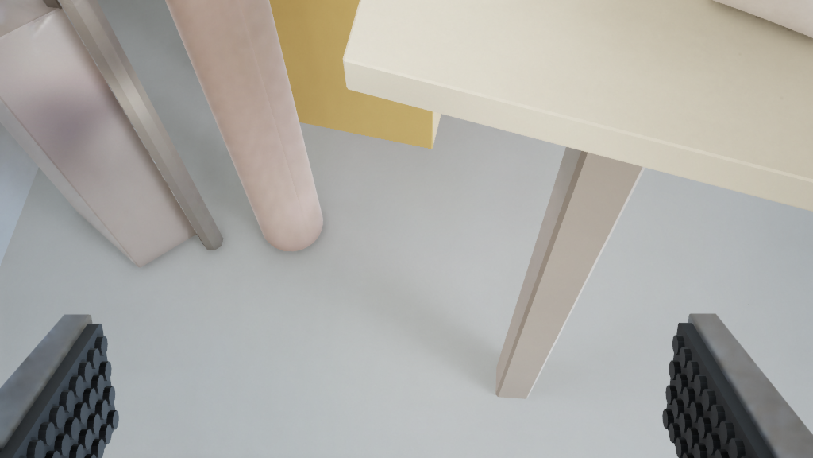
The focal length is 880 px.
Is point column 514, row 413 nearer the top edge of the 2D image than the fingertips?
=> no
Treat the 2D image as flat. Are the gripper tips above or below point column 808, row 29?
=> below
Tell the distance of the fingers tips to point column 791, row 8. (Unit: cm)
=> 29.8 centimeters
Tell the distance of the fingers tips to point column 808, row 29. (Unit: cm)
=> 30.7 centimeters
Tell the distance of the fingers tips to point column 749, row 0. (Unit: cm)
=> 29.6 centimeters
